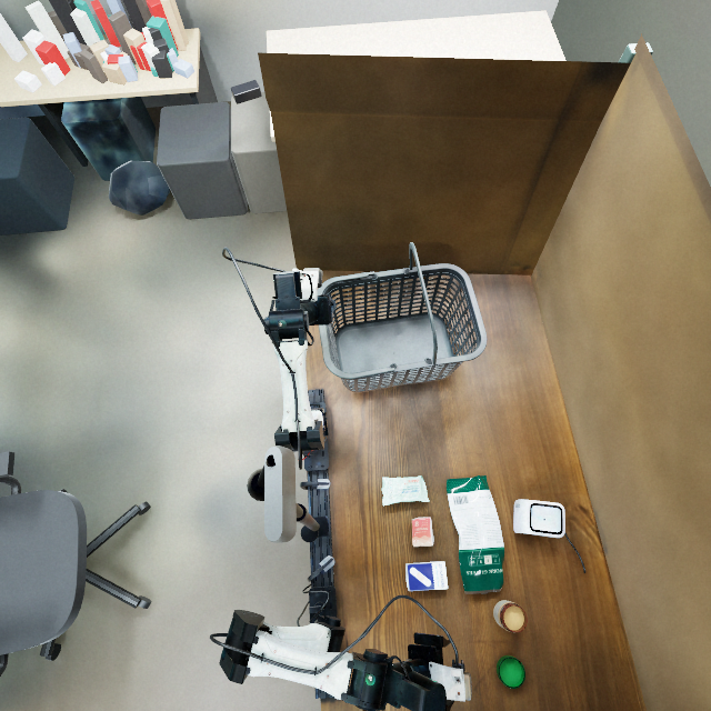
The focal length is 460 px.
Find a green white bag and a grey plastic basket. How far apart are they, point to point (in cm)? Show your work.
Green white bag: at (477, 553), depth ~ 124.4 cm
Grey plastic basket: at (389, 350), depth ~ 147.7 cm
Difference across the image ~ 58.8 cm
Depth difference = 147.7 - 124.4 = 23.3 cm
Straight-line distance = sqrt(difference across the image**2 + depth difference**2) = sqrt(58.8**2 + 23.3**2) = 63.2 cm
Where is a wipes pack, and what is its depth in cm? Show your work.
Location: (392, 494)
Opposite edges: (382, 491), (426, 489)
Size in the image = sqrt((426 - 382)**2 + (491 - 489)**2) = 44 px
Physical size ~ 12.6 cm
Depth = focal length * physical size / size in the image = 460 * 12.6 / 44 = 131.7 cm
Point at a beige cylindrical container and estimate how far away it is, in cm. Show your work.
Location: (507, 616)
Opposite edges: (504, 628), (516, 604)
Size in the image = sqrt((516 - 504)**2 + (628 - 604)**2) = 27 px
Physical size ~ 6.7 cm
Depth = focal length * physical size / size in the image = 460 * 6.7 / 27 = 114.1 cm
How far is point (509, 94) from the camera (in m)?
1.009
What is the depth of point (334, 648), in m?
1.049
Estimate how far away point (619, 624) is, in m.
1.209
